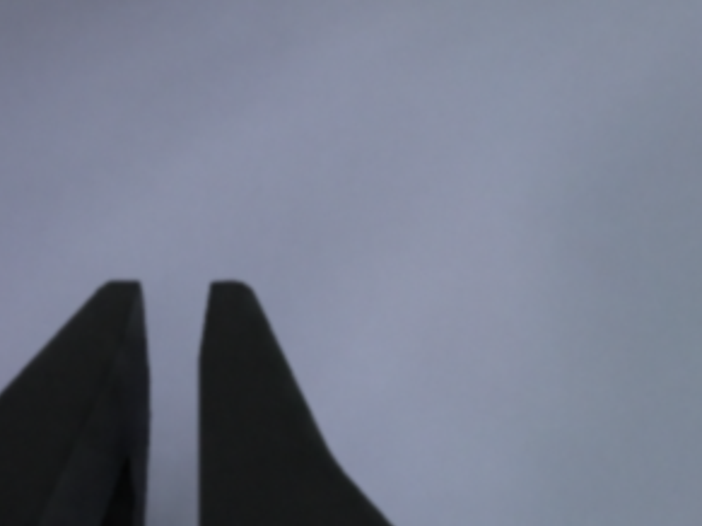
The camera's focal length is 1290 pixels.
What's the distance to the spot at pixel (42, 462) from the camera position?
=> 7.2 cm
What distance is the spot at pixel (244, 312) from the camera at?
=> 9.6 cm
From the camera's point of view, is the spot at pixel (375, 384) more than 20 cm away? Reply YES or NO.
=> NO
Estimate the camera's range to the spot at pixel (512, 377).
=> 17.1 cm
